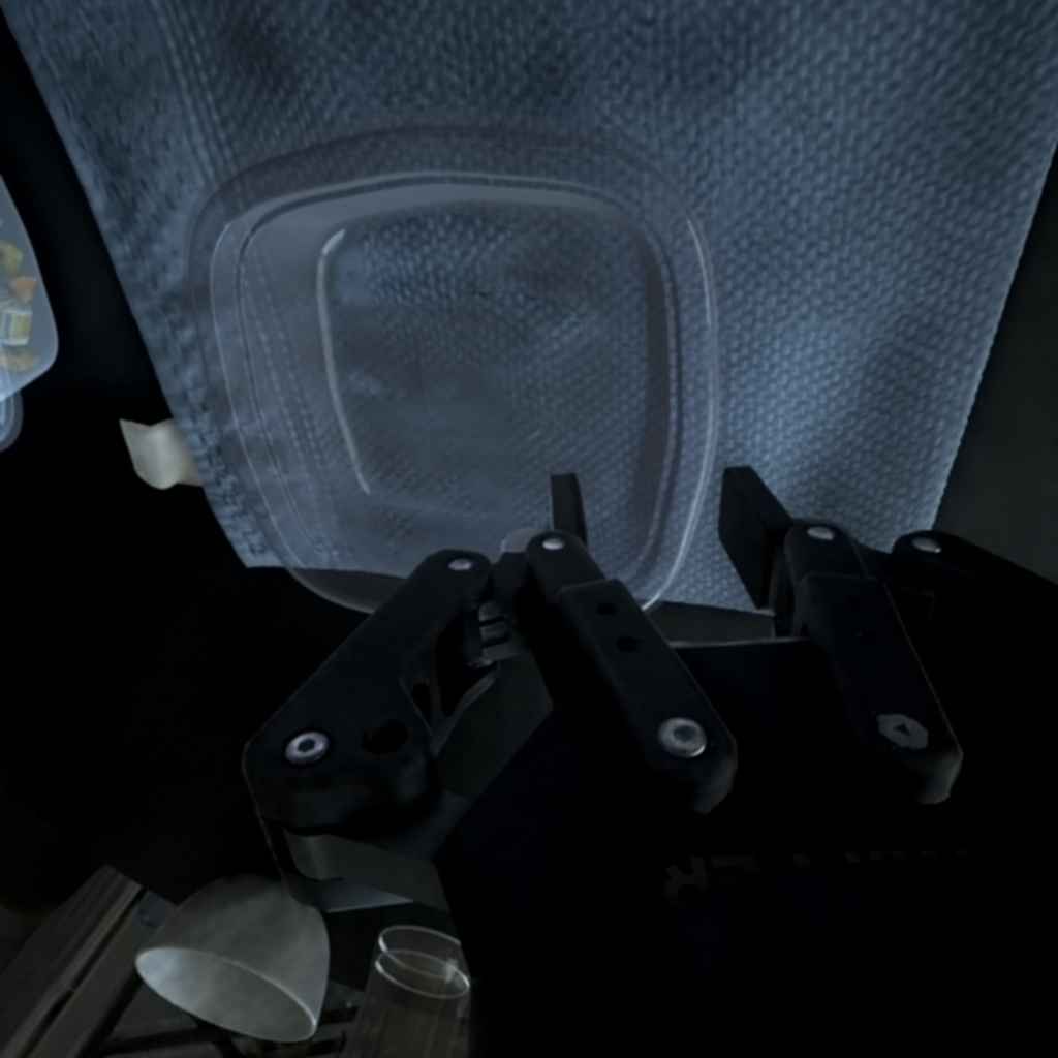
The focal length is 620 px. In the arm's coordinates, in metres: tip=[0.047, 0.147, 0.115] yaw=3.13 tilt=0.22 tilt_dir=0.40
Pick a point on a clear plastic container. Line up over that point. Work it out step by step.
Clear plastic container: at (431, 431)
Where the gripper would land: (653, 404)
Error right in the picture ~ -0.095 m
Error up in the picture ~ -0.021 m
Picture right, in the arm's axes = (cos(yaw), sin(yaw)) = (cos(3.13), sin(3.13)) = (-1.000, 0.012)
Picture up, in the arm's axes = (-sin(yaw), cos(yaw)) = (-0.012, -1.000)
Move = error right * picture right + error up * picture up = -0.095 * (-1.000, 0.012) + (-0.021) * (-0.012, -1.000) = (0.095, 0.020) m
Target = tip + move = (0.047, 0.147) + (0.095, 0.020) = (0.142, 0.167) m
Length of the move = sqrt(0.095**2 + 0.020**2) = 0.097 m
Lined up before the move (within 0.02 m)? 0.097 >= 0.02, so no
